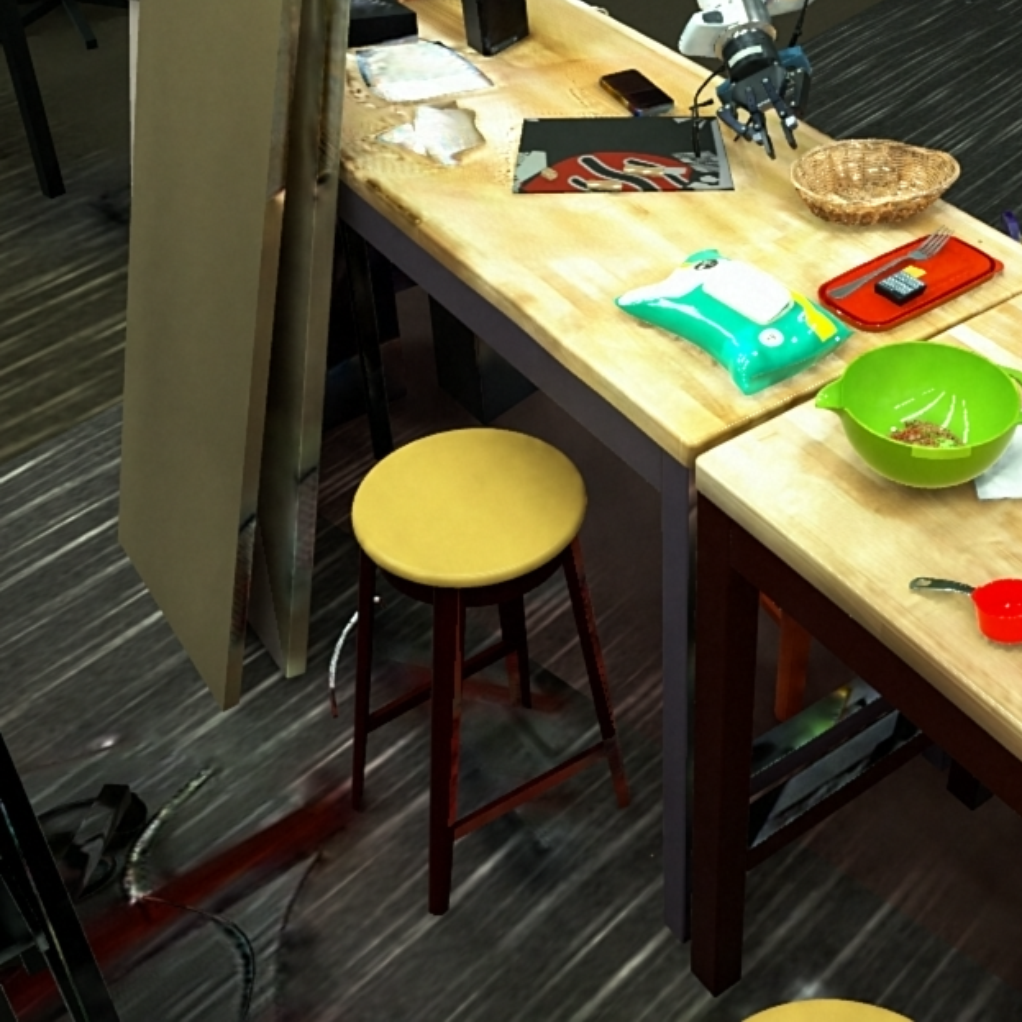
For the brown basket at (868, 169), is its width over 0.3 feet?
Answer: yes
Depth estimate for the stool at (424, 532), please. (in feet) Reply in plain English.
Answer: Its depth is about 6.6 feet.
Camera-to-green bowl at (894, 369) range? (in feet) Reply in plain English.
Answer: That's 5.4 feet.
